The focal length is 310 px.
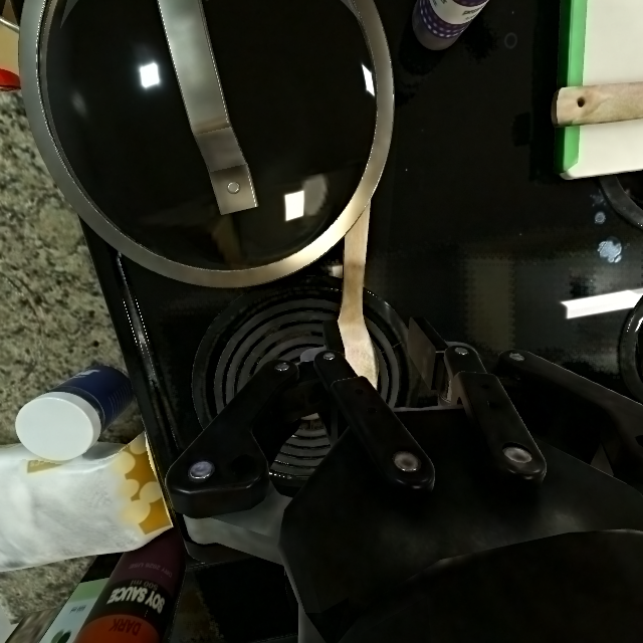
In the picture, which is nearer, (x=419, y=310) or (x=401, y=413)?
(x=401, y=413)

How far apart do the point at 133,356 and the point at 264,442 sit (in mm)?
250

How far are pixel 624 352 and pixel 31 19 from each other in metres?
0.536

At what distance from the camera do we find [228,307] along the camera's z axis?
294 millimetres

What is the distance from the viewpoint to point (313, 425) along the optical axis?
367 mm

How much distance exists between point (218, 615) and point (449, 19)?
54.6cm

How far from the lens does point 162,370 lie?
0.306 m

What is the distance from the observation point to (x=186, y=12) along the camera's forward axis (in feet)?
0.360

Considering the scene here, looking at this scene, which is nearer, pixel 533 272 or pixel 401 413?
pixel 401 413

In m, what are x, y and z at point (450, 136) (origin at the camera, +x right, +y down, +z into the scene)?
(0.118, -0.169, 0.281)

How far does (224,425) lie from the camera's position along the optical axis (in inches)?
3.41

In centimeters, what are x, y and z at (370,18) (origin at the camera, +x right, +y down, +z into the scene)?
(2.3, -14.3, 14.6)

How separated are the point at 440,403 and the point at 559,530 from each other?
0.067 meters

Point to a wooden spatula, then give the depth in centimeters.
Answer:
(602, 102), 26.1 centimeters

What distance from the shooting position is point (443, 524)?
0.203 ft

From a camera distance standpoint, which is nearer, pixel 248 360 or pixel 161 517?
pixel 248 360

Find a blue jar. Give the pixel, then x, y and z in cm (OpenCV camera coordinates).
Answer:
[117, 397], at (-21.7, 8.1, 32.8)

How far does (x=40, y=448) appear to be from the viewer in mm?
285

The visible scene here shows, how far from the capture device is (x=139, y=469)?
1.054ft
